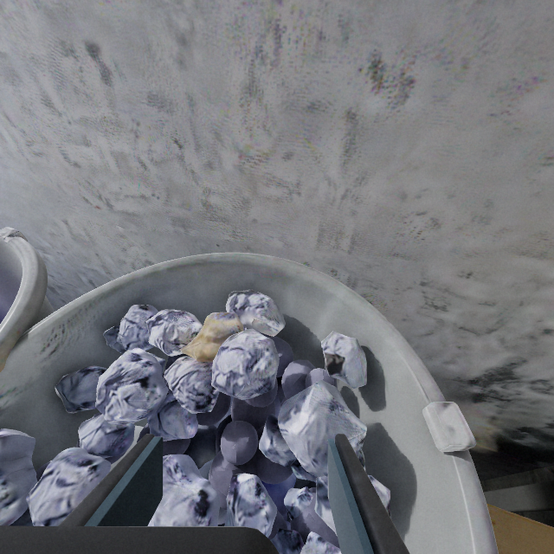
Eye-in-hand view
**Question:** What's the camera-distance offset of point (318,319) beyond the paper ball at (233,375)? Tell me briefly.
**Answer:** By about 9.9 centimeters.

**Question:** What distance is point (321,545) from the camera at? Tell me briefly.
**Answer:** Depth: 13.5 centimeters.

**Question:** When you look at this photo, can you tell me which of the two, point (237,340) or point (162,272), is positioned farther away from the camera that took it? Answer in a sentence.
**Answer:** Point (162,272) is deeper.

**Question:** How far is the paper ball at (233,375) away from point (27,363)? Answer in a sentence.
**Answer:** It's about 16.4 centimeters.

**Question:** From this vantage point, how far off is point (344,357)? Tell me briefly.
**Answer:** Looks like 18.1 centimeters.

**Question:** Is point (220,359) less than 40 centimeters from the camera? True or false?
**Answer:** True.

